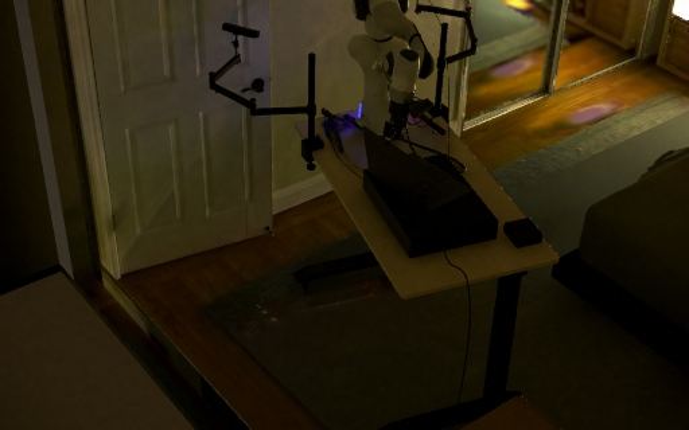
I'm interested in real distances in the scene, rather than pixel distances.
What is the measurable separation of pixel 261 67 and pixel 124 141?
70.1 cm

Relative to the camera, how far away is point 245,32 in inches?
178.14

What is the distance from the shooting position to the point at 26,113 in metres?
4.72

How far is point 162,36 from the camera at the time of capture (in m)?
4.56

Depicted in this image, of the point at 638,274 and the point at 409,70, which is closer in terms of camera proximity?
the point at 409,70

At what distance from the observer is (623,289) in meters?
4.82

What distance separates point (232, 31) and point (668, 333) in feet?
7.52

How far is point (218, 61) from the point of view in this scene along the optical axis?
475.9 centimetres

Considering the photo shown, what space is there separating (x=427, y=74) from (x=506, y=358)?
1196 millimetres

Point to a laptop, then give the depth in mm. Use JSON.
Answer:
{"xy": [429, 192], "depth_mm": 4082}

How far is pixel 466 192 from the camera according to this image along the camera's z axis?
4.09 metres

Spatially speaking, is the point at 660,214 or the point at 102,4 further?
the point at 660,214

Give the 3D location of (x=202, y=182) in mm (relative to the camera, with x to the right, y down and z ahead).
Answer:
(-672, -156, 5089)

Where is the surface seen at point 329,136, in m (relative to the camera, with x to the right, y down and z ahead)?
(-0.066, -0.335, 4.575)

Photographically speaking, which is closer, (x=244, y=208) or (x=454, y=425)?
(x=454, y=425)

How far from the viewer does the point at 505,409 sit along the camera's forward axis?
3446 mm

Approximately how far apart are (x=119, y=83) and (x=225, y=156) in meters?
0.69

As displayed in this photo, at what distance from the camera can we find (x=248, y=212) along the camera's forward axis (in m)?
5.33
